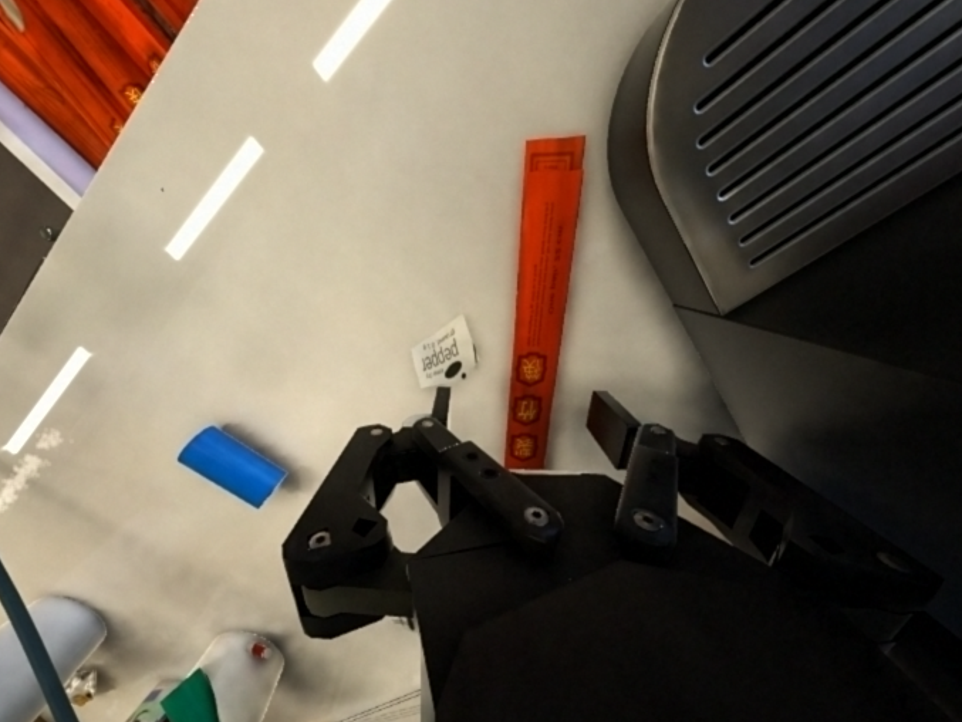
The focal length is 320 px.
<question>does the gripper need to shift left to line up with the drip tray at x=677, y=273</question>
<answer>no</answer>
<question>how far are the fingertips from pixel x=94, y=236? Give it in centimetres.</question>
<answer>26.1 cm</answer>
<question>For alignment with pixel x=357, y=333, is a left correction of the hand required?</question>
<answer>yes</answer>
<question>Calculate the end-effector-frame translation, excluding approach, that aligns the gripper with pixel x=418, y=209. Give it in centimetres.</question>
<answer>left: 5.3 cm, then up: 9.5 cm</answer>
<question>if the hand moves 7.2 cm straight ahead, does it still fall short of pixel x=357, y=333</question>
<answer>no</answer>
